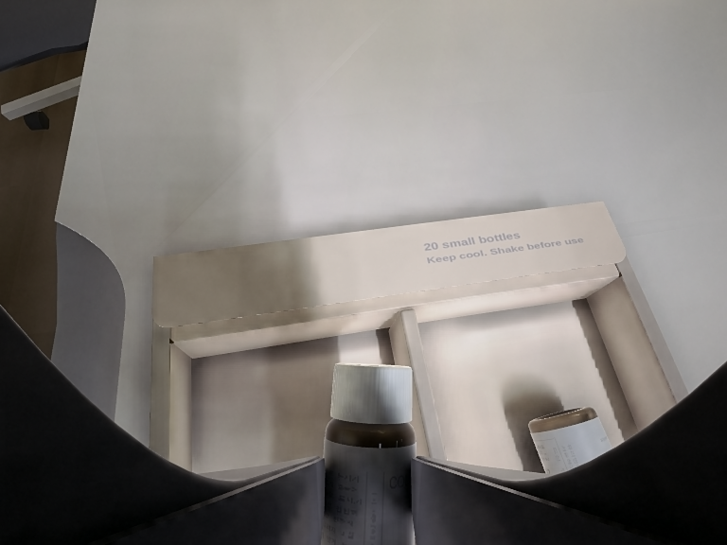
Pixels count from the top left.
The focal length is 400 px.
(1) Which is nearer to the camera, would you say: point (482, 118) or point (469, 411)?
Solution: point (469, 411)
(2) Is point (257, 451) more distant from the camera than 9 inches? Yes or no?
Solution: no
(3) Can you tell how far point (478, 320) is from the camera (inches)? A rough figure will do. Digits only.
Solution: 7
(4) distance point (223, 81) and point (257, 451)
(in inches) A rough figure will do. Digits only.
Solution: 7
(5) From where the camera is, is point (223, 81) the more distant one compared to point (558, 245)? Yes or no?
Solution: yes
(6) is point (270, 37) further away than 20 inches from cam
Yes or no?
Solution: no
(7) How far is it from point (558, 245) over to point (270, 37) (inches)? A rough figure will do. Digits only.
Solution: 8
